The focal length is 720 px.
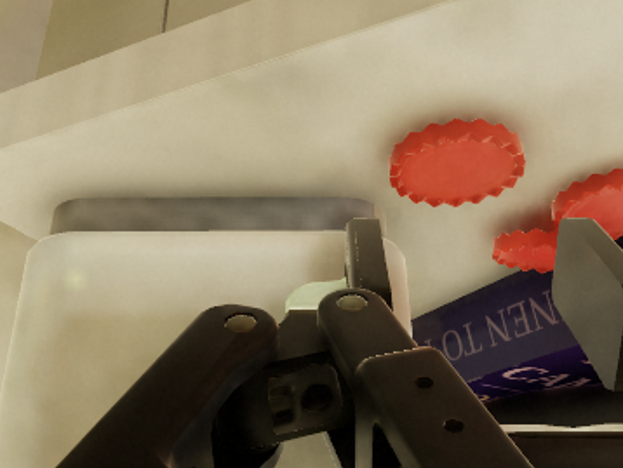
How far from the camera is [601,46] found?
140 mm

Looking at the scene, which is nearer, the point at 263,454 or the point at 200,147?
the point at 263,454

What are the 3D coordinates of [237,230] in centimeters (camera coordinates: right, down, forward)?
(-1.9, -0.1, 18.8)

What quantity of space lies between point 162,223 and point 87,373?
0.04 m

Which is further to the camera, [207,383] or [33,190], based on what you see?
[33,190]

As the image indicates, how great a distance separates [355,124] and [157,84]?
45mm

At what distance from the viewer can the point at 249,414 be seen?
0.12 m

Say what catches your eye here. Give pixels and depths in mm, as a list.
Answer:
- red disc (465, 159): 168 mm

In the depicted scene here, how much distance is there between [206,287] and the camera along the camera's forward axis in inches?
6.92

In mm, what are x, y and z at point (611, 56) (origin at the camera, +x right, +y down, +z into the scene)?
(60, -36, 143)

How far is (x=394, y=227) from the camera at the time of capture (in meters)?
0.21

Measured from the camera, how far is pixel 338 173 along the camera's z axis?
183 mm

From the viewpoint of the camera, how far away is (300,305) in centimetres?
13.1

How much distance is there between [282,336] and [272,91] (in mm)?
57

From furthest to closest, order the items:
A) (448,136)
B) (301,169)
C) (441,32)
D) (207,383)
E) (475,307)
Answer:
(475,307), (301,169), (448,136), (441,32), (207,383)

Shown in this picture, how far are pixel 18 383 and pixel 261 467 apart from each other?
0.08 m

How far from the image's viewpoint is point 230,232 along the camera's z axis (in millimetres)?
184

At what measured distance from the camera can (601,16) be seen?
133mm
